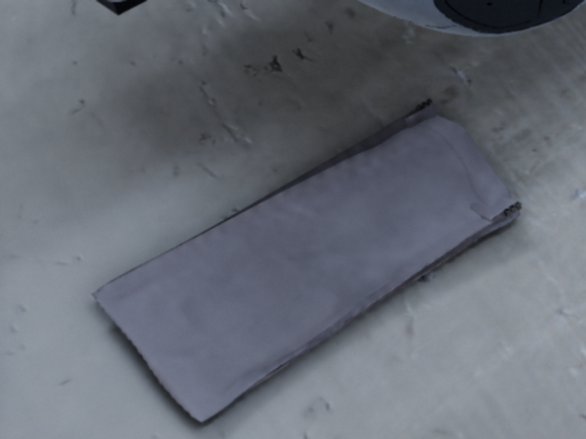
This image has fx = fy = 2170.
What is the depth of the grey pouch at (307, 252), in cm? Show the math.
Real span ≈ 18.7 cm
Edges: (144, 360), (476, 143)
Apparent span = √((476 - 144)² + (360 - 143)²) = 397 px
Depth = focal length × real span / apparent span = 2170 × 18.7 / 397 = 102.2 cm
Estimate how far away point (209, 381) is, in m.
0.940
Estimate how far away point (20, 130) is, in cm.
103.5
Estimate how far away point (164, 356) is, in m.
0.943
